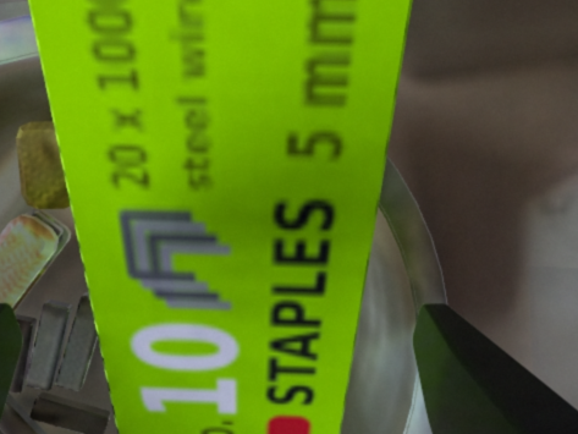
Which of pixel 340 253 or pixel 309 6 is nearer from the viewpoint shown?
pixel 309 6

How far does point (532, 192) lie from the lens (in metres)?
0.20

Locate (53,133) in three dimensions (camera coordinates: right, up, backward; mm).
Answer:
(-73, 26, -148)

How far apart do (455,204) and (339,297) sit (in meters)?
0.09

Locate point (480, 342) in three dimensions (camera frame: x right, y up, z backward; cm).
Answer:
(3.0, -2.0, -7.8)

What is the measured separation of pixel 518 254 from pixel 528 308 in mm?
23

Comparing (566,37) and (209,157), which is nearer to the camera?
(209,157)

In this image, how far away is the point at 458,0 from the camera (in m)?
0.18

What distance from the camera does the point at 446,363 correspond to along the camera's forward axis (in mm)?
79

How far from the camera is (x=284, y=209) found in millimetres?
104

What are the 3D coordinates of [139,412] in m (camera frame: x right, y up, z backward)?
(-0.043, -0.056, -0.134)

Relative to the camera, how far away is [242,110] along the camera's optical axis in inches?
3.69

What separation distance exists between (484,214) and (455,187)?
0.053 feet

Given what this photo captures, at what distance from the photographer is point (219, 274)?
11.2 centimetres

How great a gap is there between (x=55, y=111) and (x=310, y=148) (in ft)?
0.16

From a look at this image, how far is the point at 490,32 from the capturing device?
0.18 m

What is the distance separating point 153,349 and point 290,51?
80 millimetres

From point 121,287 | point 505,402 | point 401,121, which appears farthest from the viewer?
point 401,121

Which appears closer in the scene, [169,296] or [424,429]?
[169,296]

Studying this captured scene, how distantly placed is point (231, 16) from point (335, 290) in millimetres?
63

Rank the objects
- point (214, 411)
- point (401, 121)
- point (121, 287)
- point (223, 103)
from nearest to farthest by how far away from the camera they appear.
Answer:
point (223, 103) < point (121, 287) < point (214, 411) < point (401, 121)

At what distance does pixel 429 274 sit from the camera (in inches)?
5.63

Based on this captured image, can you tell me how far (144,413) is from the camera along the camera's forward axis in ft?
0.44
